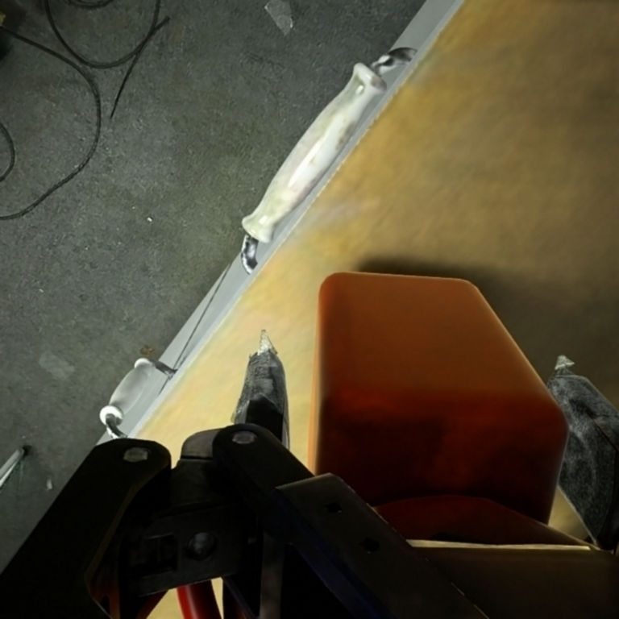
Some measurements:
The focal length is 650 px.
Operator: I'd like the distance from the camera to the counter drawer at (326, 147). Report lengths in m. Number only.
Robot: 0.314
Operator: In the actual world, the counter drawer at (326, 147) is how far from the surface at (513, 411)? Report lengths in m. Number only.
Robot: 0.203
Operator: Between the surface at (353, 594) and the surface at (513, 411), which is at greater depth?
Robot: surface at (513, 411)
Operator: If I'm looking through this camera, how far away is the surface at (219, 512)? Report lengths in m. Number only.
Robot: 0.109
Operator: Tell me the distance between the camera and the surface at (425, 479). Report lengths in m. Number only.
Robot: 0.144
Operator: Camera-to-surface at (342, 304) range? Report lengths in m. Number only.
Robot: 0.193
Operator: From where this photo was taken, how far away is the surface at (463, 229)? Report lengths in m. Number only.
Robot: 0.246
